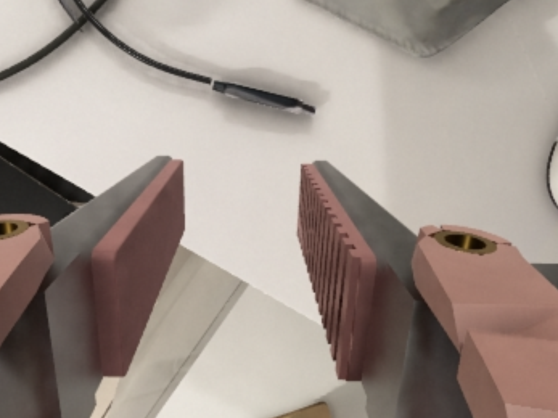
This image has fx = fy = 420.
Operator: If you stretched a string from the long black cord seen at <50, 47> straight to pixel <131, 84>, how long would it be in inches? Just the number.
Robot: 1.6
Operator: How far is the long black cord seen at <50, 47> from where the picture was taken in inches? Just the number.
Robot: 8.0
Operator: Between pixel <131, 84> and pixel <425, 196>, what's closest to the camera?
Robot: pixel <131, 84>
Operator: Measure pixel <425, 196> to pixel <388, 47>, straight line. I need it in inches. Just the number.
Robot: 3.7
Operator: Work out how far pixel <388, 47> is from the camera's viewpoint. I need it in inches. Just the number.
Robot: 9.8
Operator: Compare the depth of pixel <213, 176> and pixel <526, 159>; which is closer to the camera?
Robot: pixel <213, 176>
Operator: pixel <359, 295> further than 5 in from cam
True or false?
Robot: false
